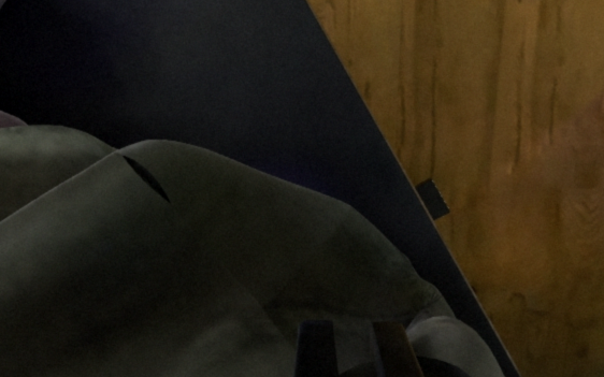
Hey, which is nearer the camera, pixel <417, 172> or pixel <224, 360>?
pixel <224, 360>
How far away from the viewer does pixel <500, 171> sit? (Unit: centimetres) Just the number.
91.9
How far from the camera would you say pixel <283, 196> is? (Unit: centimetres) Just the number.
14.3
